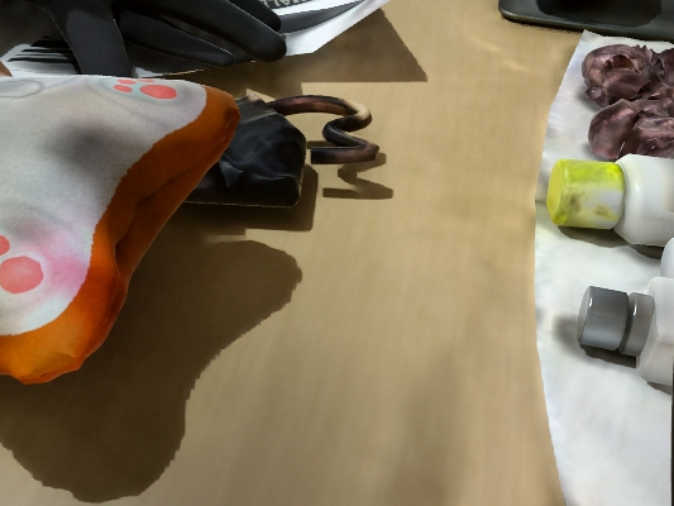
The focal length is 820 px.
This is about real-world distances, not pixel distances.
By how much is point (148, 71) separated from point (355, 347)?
0.585 ft

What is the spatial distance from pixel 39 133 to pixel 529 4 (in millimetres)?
298

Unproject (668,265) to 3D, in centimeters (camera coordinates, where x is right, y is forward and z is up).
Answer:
(10.5, 25.6, -0.4)

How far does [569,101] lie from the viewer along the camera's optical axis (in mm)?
349

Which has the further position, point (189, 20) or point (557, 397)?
point (189, 20)

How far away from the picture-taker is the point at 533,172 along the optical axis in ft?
1.019

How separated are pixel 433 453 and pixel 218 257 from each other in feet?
0.317

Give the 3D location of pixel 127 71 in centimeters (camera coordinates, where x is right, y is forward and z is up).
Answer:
(-8.2, 32.0, 7.0)

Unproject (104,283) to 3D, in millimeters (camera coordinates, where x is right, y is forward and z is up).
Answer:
(-54, 191, -7)

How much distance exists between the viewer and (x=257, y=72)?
359mm

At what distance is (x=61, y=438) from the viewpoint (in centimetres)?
20.6

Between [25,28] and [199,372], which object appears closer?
[199,372]

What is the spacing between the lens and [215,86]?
13.68 inches

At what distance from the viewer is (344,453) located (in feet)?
0.679

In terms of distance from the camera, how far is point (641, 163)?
10.76 inches

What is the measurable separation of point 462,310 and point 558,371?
3.7cm

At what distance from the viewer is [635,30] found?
0.404 metres

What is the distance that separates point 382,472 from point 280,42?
0.648 feet

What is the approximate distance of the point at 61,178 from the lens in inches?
7.71

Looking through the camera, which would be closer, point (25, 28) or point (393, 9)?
point (25, 28)

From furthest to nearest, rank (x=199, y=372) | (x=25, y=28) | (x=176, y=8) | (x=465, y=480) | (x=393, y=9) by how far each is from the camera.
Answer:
(x=393, y=9), (x=25, y=28), (x=176, y=8), (x=199, y=372), (x=465, y=480)

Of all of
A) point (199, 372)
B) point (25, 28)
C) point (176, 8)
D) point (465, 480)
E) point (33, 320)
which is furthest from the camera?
point (25, 28)

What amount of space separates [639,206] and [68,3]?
0.774 ft
